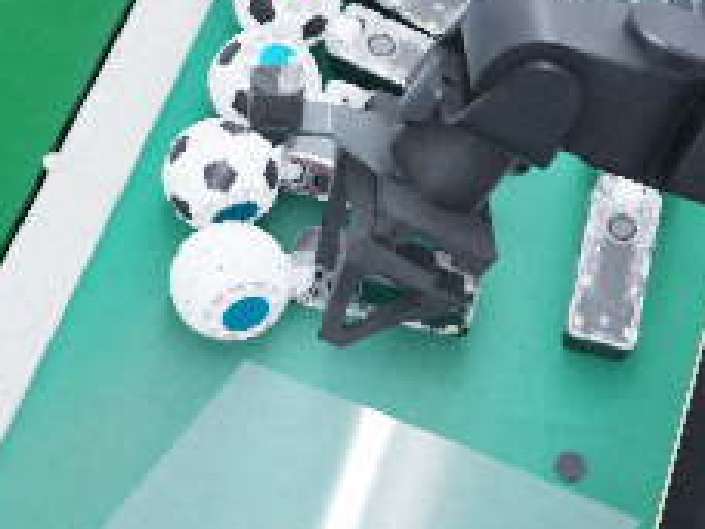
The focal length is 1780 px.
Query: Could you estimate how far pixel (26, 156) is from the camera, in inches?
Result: Around 42.0 inches
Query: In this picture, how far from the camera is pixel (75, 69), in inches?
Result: Around 43.3 inches
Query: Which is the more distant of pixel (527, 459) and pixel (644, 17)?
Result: Pixel (527, 459)
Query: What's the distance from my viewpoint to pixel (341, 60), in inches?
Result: Around 42.8 inches
